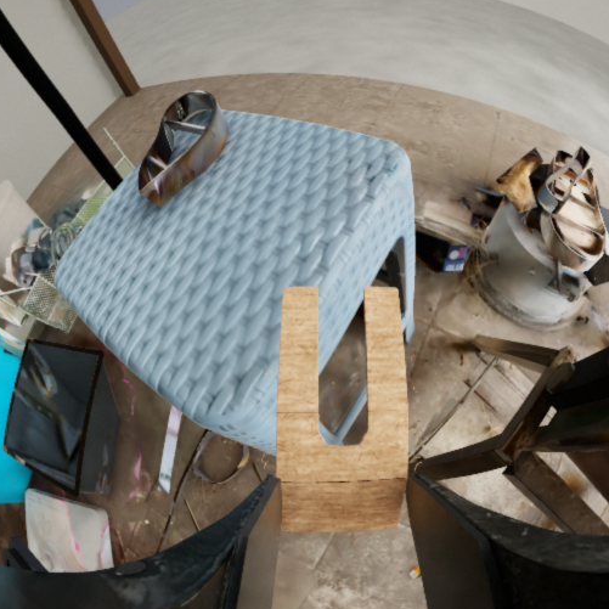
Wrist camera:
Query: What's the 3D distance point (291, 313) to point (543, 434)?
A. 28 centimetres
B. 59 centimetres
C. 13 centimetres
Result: A.
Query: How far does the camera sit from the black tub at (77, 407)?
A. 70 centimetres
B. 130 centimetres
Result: A.
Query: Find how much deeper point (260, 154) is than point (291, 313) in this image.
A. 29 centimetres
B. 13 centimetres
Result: B.
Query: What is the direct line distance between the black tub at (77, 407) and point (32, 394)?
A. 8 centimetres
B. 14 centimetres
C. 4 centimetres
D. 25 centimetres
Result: B.
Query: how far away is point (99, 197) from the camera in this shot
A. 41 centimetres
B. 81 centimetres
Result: B.
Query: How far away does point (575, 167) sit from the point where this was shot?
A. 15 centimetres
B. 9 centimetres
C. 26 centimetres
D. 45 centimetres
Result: D.
